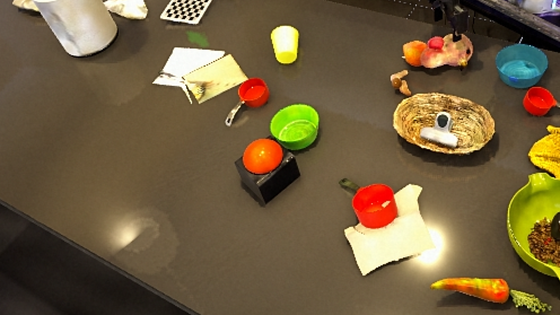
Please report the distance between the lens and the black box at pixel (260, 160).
122 centimeters

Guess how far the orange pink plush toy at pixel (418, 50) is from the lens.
137 centimeters

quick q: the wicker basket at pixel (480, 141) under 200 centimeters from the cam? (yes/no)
Yes

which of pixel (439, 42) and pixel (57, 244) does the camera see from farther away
Pixel (57, 244)

